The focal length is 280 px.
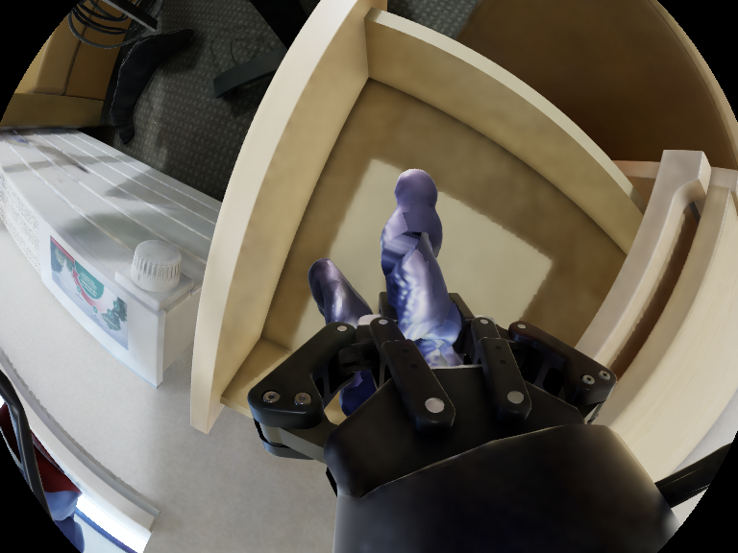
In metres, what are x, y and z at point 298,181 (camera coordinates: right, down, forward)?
(-0.052, -0.069, 0.189)

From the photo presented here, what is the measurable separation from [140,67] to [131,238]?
0.905 meters

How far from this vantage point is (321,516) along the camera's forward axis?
0.772ft

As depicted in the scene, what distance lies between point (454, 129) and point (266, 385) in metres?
0.258

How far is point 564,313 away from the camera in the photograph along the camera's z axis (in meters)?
0.290

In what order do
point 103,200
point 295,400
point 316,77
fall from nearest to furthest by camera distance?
1. point 295,400
2. point 316,77
3. point 103,200

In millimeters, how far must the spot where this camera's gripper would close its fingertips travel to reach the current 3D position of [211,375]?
155

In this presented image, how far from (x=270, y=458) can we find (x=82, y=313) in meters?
0.333

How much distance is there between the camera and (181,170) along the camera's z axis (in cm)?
74.1

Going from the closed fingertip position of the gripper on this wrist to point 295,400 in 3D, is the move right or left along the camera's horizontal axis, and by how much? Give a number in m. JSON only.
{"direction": "left", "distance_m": 0.052}

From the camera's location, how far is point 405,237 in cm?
13.3

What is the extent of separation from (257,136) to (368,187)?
0.145 m

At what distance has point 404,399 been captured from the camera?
0.243 ft

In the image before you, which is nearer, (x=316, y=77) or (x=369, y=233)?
(x=316, y=77)

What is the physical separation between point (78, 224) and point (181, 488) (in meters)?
0.381

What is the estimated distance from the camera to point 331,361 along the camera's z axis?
0.116 m

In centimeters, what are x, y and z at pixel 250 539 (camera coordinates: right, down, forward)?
(-12.2, 27.1, 17.2)

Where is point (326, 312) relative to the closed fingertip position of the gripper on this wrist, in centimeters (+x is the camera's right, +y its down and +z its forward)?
(-6.3, 0.9, 3.7)

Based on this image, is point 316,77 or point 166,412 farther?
point 166,412

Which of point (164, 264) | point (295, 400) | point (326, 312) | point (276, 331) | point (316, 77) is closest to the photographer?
point (295, 400)

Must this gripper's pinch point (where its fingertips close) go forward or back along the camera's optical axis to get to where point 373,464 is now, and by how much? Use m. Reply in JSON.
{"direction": "back", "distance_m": 0.113}

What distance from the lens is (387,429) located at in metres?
0.066

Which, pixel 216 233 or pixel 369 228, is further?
pixel 369 228

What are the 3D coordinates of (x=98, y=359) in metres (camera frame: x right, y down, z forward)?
(-0.365, 0.112, 0.231)

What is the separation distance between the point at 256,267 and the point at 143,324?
0.186 metres

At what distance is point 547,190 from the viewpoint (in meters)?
0.243

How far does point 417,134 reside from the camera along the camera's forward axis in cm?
23.3
